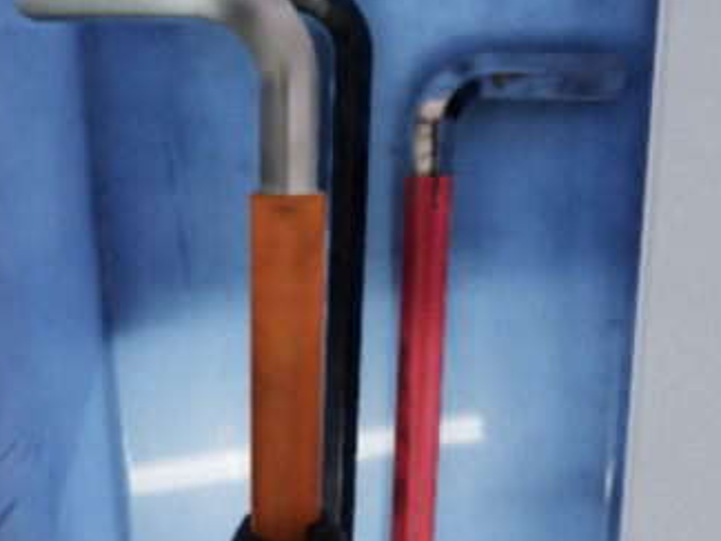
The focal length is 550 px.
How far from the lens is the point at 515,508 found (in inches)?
6.71

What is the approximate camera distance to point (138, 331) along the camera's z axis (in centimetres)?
13.9

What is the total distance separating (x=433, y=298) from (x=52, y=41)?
0.10 metres

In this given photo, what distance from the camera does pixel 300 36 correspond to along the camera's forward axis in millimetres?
71

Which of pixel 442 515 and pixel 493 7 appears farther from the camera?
pixel 442 515

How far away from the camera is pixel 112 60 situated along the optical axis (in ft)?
0.41

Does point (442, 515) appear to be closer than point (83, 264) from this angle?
No

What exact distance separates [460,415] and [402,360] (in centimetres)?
2.9

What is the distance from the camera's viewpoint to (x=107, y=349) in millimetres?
137

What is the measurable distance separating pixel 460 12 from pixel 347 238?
63 millimetres

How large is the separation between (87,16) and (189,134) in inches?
2.47

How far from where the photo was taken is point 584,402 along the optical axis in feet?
0.55

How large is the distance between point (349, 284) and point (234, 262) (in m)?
0.03

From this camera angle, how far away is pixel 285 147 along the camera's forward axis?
0.239 feet

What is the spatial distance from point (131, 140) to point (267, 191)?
7.2cm

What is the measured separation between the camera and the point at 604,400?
0.17m

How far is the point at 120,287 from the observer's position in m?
0.14

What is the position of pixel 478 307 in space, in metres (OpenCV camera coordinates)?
(0.031, 0.009, 0.155)

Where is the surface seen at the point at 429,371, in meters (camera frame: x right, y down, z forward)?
(0.016, 0.025, 0.143)

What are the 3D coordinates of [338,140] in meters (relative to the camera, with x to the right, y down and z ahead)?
(-0.006, -0.031, 0.130)

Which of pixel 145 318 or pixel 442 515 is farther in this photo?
pixel 442 515
